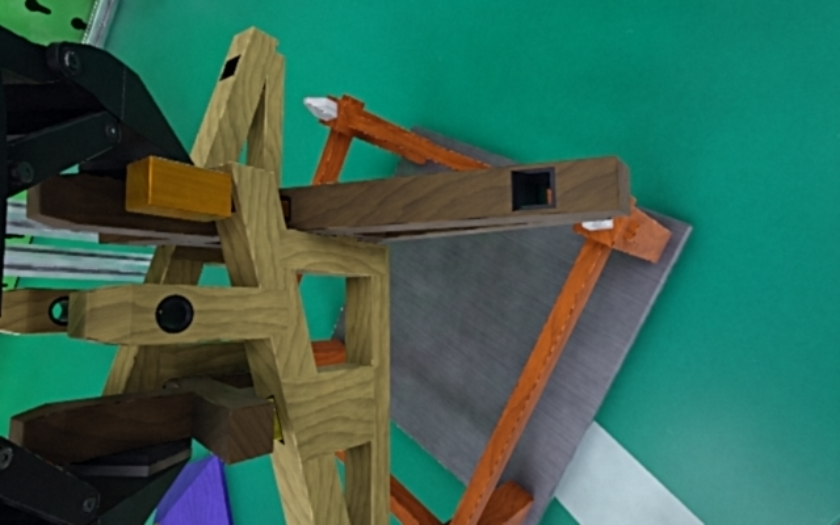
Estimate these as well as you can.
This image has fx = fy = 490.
How far forward along the approach axis does the spot at pixel (487, 271) sit relative to the gripper's fingertips? Reply in plain English.
Answer:
Measured along the approach axis, the fingertips are short of the spot at pixel (487, 271) by 13.3 cm.
The metal stand located at (80, 268) is on the left or the right of the end effector? Reply in plain English.
Answer:
The side of the gripper that the metal stand located at (80, 268) is on is the left.
relative position of the spot at pixel (822, 491) wrt fingertips in gripper coords
Reply in plain English.
Answer:
My fingers reach the spot at pixel (822, 491) once I move 24.7 cm right, 7.5 cm down and 6.5 cm forward.
How does the arm need to move the fingertips, in the gripper frame, to reach the spot at pixel (710, 204)? Reply in plain English.
Answer:
The displacement from the fingertips to the spot at pixel (710, 204) in the end-effector frame is 21.7 cm right, 5.1 cm up and 8.2 cm forward.
